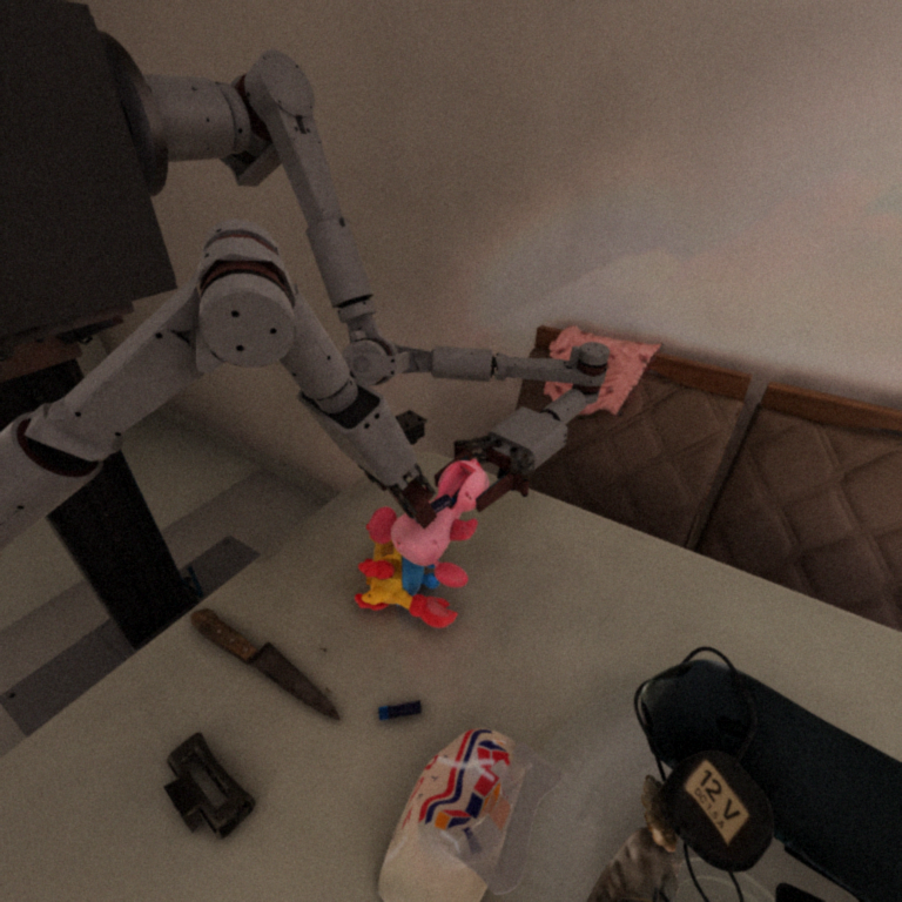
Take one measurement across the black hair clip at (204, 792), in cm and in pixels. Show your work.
Actual size ~ 10.1 cm
Edge pixels: (171, 751), (234, 829)
Apparent size = sqrt((234 - 171)**2 + (829 - 751)**2) = 100 px
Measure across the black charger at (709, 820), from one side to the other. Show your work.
Actual size ~ 8.5 cm
Edge pixels: (686, 844), (752, 778)
Apparent size = sqrt((752 - 686)**2 + (844 - 778)**2) = 93 px
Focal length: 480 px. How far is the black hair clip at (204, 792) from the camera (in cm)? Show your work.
Depth = focal length * actual size / apparent size = 480 * 10.1 / 100 = 48.5 cm
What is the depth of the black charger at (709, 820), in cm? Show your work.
Depth = focal length * actual size / apparent size = 480 * 8.5 / 93 = 43.9 cm
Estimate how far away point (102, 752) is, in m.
0.531
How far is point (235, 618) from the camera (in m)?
0.671
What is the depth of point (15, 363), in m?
0.682
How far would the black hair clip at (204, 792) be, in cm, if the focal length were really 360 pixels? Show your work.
Depth = focal length * actual size / apparent size = 360 * 10.1 / 100 = 36.4 cm
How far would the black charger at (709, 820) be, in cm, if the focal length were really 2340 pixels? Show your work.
Depth = focal length * actual size / apparent size = 2340 * 8.5 / 93 = 213.9 cm
